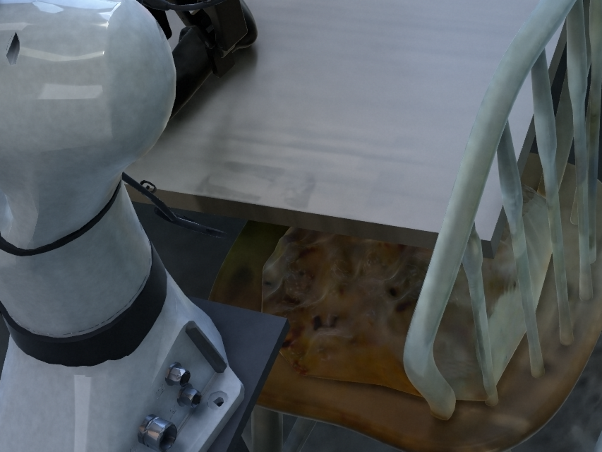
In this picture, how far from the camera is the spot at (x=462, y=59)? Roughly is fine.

1.2 meters

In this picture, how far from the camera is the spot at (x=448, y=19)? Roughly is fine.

1.3 meters

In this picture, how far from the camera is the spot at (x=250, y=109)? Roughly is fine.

1.2 meters

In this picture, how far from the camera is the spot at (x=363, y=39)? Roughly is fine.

1.3 meters

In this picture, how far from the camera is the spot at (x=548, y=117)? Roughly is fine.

1.1 meters

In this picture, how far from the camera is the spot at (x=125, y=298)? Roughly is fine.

0.9 meters

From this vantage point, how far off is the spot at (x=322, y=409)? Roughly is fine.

1.4 meters

